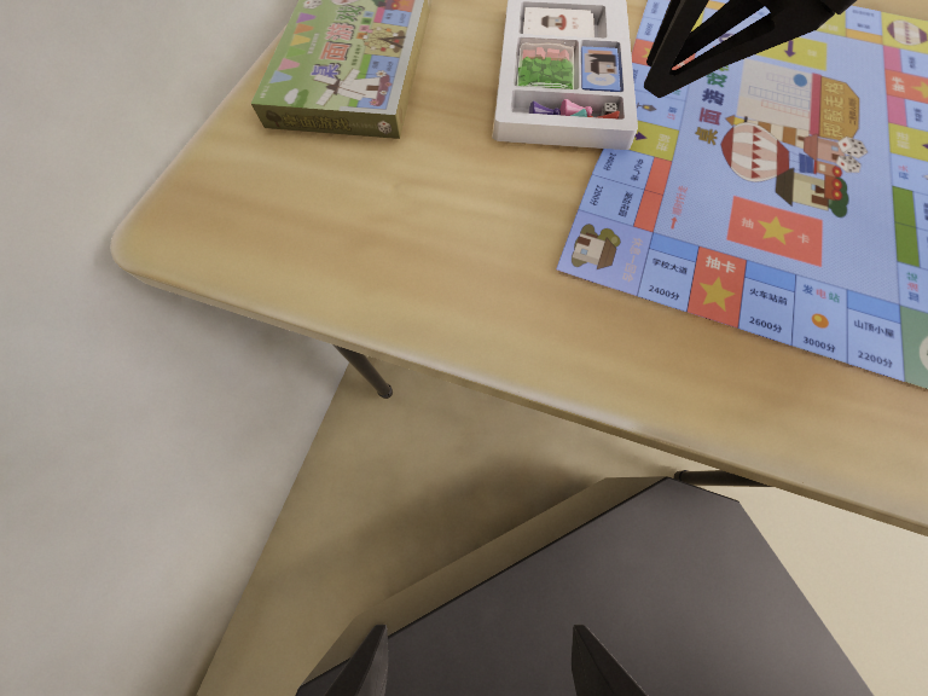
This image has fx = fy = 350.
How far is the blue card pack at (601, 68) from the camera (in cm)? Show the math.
Actual size ≈ 3.1 cm
Opposite edges: (581, 68), (618, 68)
Size in the image = 618 - 581 = 37 px
Distance from the camera = focal length · actual size / size in the image = 350 · 3.1 / 37 = 29.3 cm
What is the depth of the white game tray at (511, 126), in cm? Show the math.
Actual size ≈ 11.2 cm
Opposite edges: (500, 67), (632, 75)
Size in the image = √((632 - 500)² + (75 - 67)²) = 132 px
Distance from the camera = focal length · actual size / size in the image = 350 · 11.2 / 132 = 29.7 cm
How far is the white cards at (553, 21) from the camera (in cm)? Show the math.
Actual size ≈ 6.3 cm
Opposite edges: (524, 20), (593, 24)
Size in the image = √((593 - 524)² + (24 - 20)²) = 69 px
Distance from the camera = focal length · actual size / size in the image = 350 · 6.3 / 69 = 32.0 cm
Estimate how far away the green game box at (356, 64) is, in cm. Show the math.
Actual size ≈ 12.1 cm
Opposite edges: (271, 58), (415, 69)
Size in the image = √((415 - 271)² + (69 - 58)²) = 144 px
Distance from the camera = focal length · actual size / size in the image = 350 · 12.1 / 144 = 29.4 cm
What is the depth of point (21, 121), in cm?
20.9
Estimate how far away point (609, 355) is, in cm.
22.9
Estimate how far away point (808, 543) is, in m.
0.644
